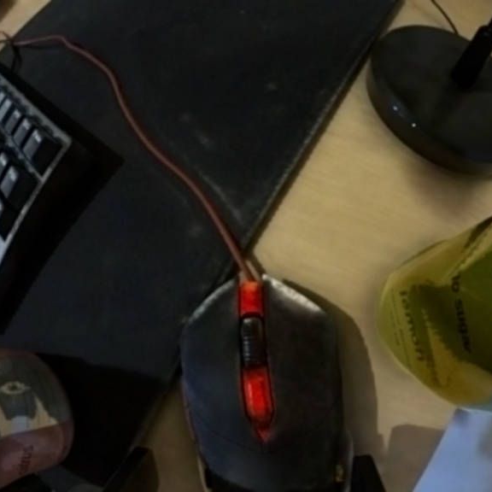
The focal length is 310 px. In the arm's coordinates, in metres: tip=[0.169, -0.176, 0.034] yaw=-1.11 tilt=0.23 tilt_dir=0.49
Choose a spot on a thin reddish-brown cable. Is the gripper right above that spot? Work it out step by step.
Thin reddish-brown cable: pixel (228, 238)
Going straight down, the gripper lands at: (257, 443)
Offset right in the picture: about -0.013 m
Offset up in the picture: about 0.097 m
Picture right, in the arm's axes = (cos(yaw), sin(yaw)) = (cos(-1.11), sin(-1.11)) = (0.445, -0.896)
Picture up, in the arm's axes = (-sin(yaw), cos(yaw)) = (0.896, 0.445)
Move = offset right * picture right + offset up * picture up = -0.013 * (0.445, -0.896) + 0.097 * (0.896, 0.445) = (0.081, 0.055) m
Goal = tip + move = (0.169, -0.176) + (0.081, 0.055) = (0.250, -0.121) m
Distance to move = sqrt(0.081^2 + 0.055^2) = 0.098 m
Lined up (within 0.02 m)? 0.098 >= 0.02, so no
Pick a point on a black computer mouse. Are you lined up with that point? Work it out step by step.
Black computer mouse: pixel (232, 348)
Going straight down, the gripper lands at: (257, 443)
Offset right in the picture: about -0.006 m
Offset up in the picture: about 0.050 m
Picture right, in the arm's axes = (cos(yaw), sin(yaw)) = (cos(-1.11), sin(-1.11)) = (0.445, -0.896)
Picture up, in the arm's axes = (-sin(yaw), cos(yaw)) = (0.896, 0.445)
Move = offset right * picture right + offset up * picture up = -0.006 * (0.445, -0.896) + 0.050 * (0.896, 0.445) = (0.042, 0.028) m
Goal = tip + move = (0.169, -0.176) + (0.042, 0.028) = (0.211, -0.148) m
Distance to move = sqrt(0.042^2 + 0.028^2) = 0.050 m
Lined up (within 0.02 m)? 0.050 >= 0.02, so no
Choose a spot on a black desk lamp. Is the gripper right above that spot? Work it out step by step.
Black desk lamp: pixel (407, 76)
Going straight down, the gripper lands at: (257, 443)
Offset right in the picture: about 0.082 m
Offset up in the picture: about 0.189 m
Picture right, in the arm's axes = (cos(yaw), sin(yaw)) = (cos(-1.11), sin(-1.11)) = (0.445, -0.896)
Picture up, in the arm's axes = (-sin(yaw), cos(yaw)) = (0.896, 0.445)
Move = offset right * picture right + offset up * picture up = 0.082 * (0.445, -0.896) + 0.189 * (0.896, 0.445) = (0.206, 0.011) m
Goal = tip + move = (0.169, -0.176) + (0.206, 0.011) = (0.375, -0.165) m
Distance to move = sqrt(0.206^2 + 0.011^2) = 0.206 m
Lined up (within 0.02 m)? 0.206 >= 0.02, so no
